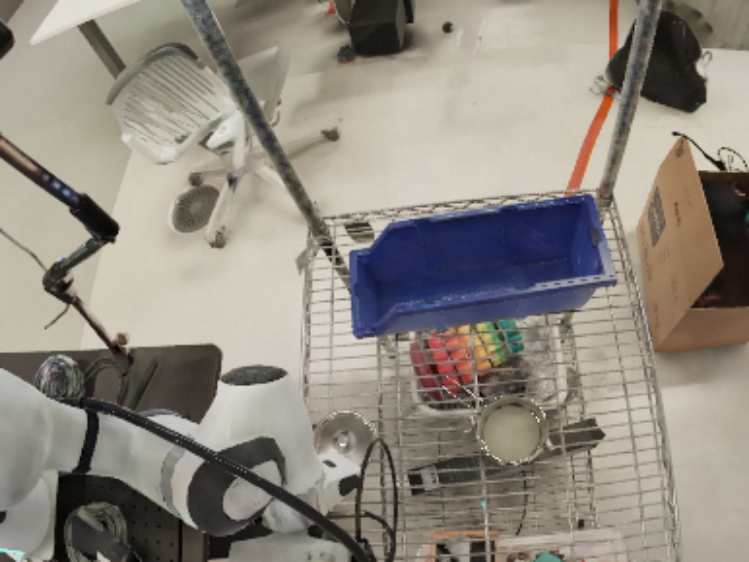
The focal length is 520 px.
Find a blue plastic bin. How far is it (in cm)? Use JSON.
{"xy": [396, 266], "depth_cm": 78.5}
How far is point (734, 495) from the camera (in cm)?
124.3
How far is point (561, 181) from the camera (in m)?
1.718
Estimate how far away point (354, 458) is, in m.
0.715
